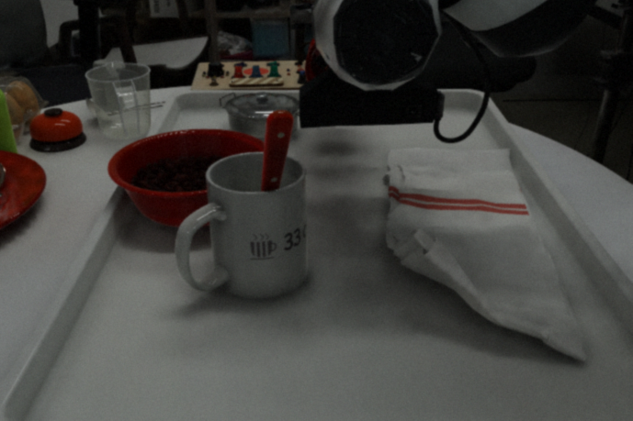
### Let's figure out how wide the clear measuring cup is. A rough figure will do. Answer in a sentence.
The clear measuring cup is approximately 0.07 m in width.

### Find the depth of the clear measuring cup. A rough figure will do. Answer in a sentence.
The depth at the clear measuring cup is 0.79 m.

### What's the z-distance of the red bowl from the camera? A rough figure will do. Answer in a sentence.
From where the picture was taken, the red bowl is about 0.70 m away.

